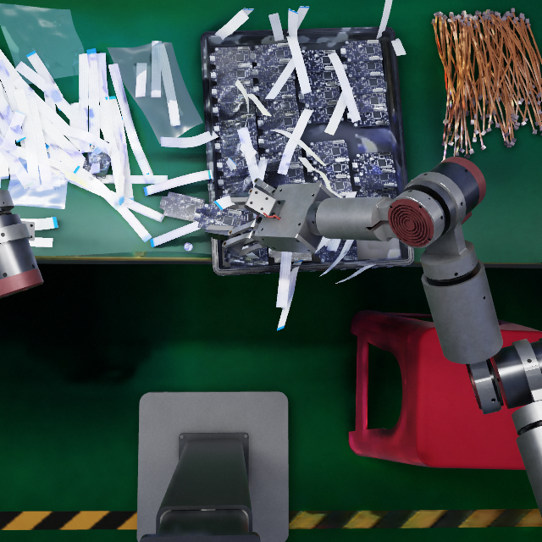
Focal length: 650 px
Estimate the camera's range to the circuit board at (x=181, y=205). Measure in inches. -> 42.8 in
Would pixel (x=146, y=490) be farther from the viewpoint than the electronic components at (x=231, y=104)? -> yes
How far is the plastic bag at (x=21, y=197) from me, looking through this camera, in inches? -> 42.4 in
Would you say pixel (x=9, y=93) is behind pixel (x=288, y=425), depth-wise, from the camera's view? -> no
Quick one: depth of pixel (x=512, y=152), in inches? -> 45.1 in
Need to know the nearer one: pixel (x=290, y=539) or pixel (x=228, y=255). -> pixel (x=228, y=255)
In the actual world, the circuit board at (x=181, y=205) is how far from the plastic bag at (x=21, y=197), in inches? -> 10.4 in
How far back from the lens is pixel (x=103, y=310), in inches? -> 75.1 in
